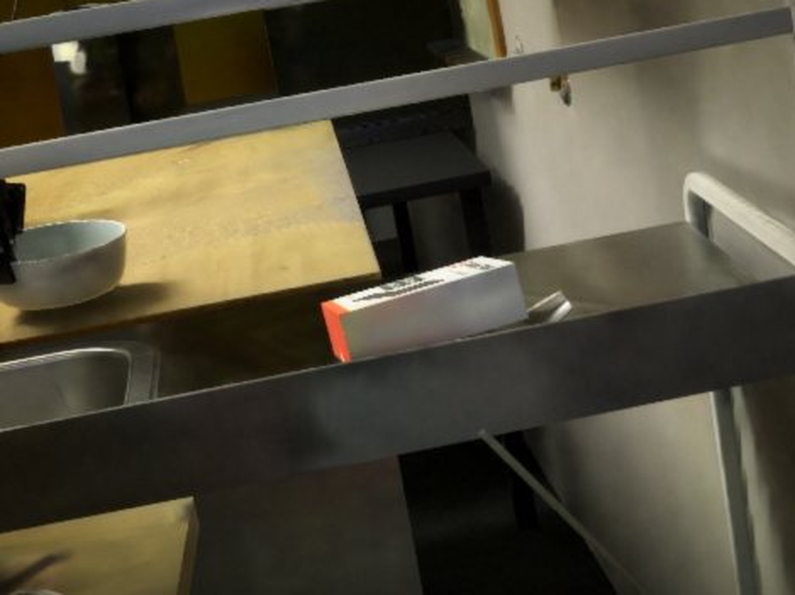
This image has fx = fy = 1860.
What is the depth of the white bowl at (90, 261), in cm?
220.0
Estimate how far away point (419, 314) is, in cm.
161.9
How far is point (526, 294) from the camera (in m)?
1.967
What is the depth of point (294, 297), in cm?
210.5
